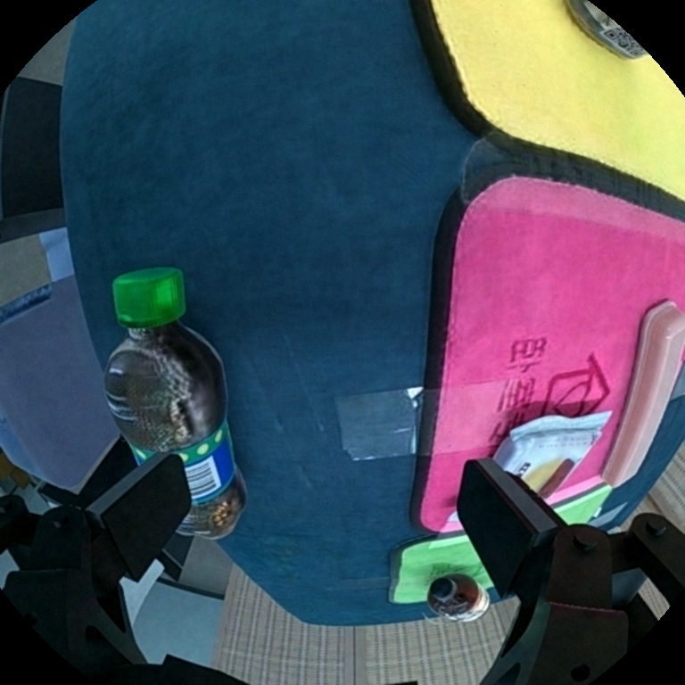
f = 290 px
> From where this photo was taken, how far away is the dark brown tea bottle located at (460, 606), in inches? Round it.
The depth is 9 in.
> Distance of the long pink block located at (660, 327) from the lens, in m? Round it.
0.11 m or so.
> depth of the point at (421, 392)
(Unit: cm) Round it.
Approximately 15 cm.
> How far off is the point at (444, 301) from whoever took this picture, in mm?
Roughly 127 mm.
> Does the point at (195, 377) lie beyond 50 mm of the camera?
yes
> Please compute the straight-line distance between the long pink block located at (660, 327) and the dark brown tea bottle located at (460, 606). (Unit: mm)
roughly 341 mm
